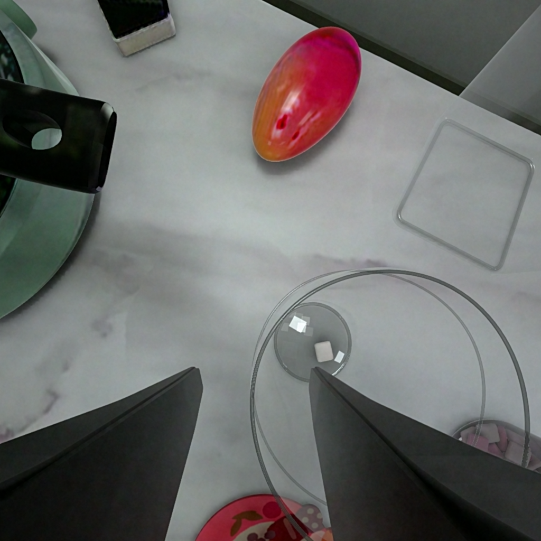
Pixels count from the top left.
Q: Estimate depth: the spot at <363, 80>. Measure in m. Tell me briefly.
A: 0.269m or so.
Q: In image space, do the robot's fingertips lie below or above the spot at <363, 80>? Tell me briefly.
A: The robot's fingertips appear below the spot at <363, 80> in the photo.
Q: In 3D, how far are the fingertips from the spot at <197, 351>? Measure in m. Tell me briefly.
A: About 0.154m straight-line.
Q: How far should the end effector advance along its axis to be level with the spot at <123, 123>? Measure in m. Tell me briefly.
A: The spot at <123, 123>: 0.228m.
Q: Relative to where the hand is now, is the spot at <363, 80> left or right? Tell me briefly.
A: Right.
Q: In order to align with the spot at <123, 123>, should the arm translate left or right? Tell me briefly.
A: Left, no doubt.
